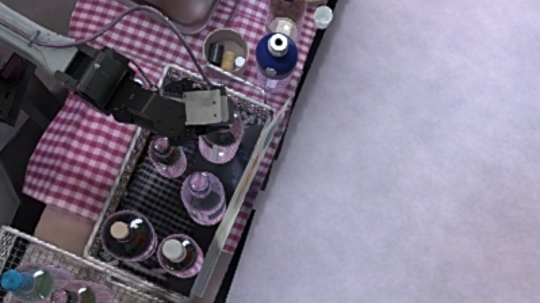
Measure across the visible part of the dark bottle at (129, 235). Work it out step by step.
Actual size ~ 9.2 cm
Endpoints: (101, 235), (155, 235)
Size in the image = 155 - 101 = 54 px
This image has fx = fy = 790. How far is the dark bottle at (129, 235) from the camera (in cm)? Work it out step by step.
Depth = focal length * actual size / size in the image = 790 * 9.2 / 54 = 134.6 cm
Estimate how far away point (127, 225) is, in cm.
138.3
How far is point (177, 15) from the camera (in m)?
1.65
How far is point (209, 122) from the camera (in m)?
1.24
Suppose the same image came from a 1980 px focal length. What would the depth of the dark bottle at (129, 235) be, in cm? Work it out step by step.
Depth = focal length * actual size / size in the image = 1980 * 9.2 / 54 = 337.3 cm
